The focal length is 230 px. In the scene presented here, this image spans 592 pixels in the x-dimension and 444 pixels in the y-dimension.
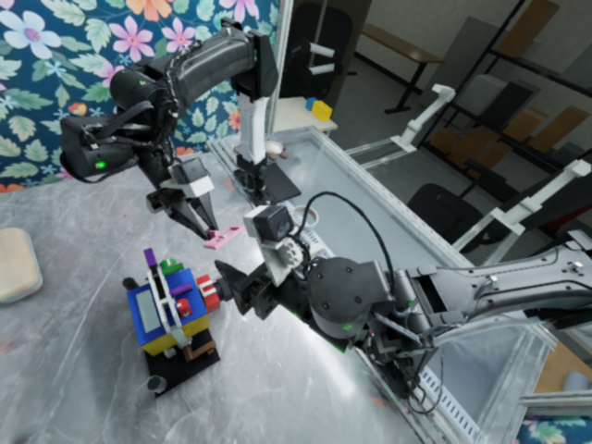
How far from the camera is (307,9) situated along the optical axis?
5.089ft

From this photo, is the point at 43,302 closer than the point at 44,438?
No

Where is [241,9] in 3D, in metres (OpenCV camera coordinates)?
(-0.162, -0.635, 0.696)

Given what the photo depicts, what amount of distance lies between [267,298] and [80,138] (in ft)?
0.983

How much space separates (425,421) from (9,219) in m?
1.092

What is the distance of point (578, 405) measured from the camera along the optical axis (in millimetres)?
475

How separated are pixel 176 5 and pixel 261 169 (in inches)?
18.45

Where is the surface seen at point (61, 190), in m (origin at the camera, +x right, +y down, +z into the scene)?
(-0.671, -0.091, 0.666)

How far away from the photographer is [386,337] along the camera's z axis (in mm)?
240

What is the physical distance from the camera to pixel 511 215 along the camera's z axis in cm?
100.7

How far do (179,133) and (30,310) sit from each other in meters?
0.649

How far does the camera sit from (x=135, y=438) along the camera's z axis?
39.8cm

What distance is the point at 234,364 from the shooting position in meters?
0.495

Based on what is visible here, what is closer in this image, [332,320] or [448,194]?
[332,320]

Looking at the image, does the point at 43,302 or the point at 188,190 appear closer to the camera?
the point at 188,190

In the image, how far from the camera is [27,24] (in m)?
0.496

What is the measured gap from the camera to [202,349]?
0.474 meters
